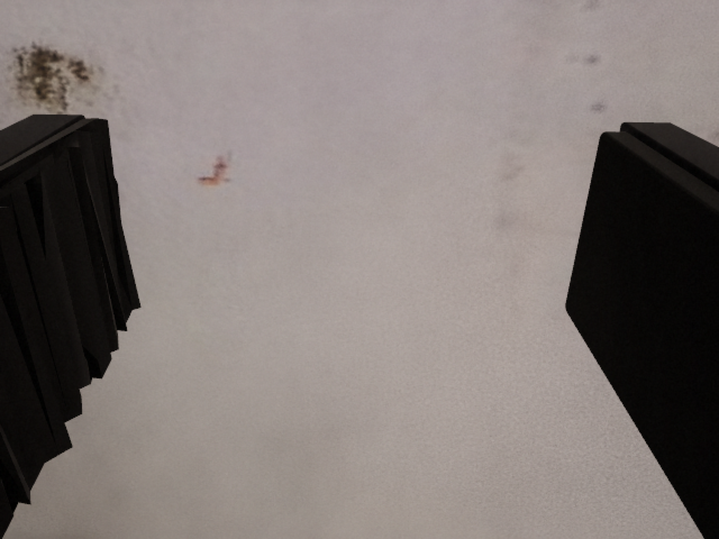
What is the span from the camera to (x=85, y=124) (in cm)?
7.2

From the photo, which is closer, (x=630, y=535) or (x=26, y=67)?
(x=26, y=67)

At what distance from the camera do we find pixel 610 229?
2.94 inches

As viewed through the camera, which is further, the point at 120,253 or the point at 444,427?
the point at 444,427

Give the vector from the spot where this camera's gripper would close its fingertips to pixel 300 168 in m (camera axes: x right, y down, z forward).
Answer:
(-0.018, -0.025, 0.105)

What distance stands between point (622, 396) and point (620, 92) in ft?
0.46

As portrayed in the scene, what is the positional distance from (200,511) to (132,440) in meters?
0.04

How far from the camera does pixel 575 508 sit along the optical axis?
22.3 cm

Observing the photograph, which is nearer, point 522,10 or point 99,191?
point 99,191

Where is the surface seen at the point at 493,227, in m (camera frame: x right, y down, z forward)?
(0.043, -0.013, 0.194)

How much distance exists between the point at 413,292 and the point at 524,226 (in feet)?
0.14

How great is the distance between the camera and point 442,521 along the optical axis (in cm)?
22.4

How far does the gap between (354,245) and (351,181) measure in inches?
0.81

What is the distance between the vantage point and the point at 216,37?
17.7 centimetres

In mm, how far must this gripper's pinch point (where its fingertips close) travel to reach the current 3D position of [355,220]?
110

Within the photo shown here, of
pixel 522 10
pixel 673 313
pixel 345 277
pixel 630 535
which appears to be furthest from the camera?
pixel 630 535

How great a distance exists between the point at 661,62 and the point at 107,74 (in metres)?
0.17

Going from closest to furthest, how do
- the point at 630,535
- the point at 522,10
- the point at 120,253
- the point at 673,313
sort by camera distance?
the point at 673,313 < the point at 120,253 < the point at 522,10 < the point at 630,535

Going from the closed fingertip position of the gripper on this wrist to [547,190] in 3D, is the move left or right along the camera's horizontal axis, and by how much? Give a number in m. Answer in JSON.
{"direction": "right", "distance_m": 0.060}

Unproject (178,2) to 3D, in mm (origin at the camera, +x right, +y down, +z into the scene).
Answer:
(-52, -77, 175)

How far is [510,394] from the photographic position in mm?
210

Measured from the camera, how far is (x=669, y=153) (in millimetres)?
67

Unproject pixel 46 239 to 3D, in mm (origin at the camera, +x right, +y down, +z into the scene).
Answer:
(-32, -3, 61)

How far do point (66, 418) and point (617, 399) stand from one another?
191 mm

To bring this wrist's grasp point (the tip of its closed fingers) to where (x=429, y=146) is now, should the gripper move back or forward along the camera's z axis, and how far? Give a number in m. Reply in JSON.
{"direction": "forward", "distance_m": 0.103}

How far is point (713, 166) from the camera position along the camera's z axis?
62 millimetres

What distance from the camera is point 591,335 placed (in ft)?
0.26
